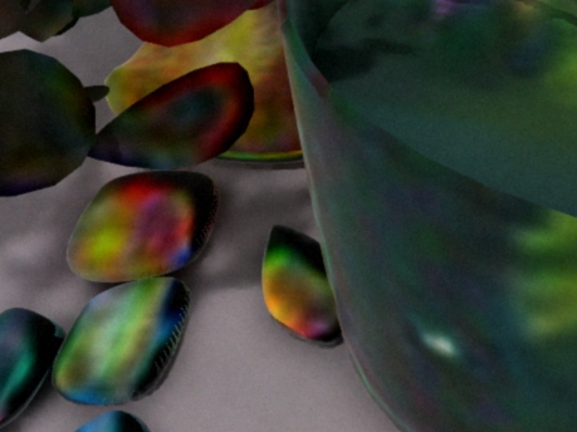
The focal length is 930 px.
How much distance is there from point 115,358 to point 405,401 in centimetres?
7.9

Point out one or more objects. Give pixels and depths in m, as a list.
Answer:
- multicoloured trinket [156,216]: 0.289 m
- green trinket [111,358]: 0.250 m

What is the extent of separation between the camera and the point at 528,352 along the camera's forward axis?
17.5 cm

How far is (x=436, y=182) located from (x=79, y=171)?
0.627 feet

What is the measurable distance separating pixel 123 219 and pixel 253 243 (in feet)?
0.14

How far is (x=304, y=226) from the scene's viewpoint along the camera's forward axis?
29.9cm

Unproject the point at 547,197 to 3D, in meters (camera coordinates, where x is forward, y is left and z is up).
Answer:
(0.191, -0.052, 0.004)

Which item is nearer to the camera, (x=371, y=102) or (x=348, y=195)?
(x=348, y=195)

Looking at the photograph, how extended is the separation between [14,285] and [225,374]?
0.07 m

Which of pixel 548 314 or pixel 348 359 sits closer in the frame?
pixel 548 314

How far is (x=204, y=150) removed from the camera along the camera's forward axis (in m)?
0.19

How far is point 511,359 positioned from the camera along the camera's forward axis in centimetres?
18.0

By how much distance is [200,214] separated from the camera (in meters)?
0.29

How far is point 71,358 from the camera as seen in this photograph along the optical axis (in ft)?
0.82

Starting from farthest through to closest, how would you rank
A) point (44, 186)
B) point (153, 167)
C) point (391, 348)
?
point (391, 348)
point (153, 167)
point (44, 186)

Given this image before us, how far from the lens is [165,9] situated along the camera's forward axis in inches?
6.79

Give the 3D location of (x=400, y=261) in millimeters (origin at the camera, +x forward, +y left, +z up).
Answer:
(183, -22, -9)

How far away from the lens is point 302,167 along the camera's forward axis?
12.57 inches
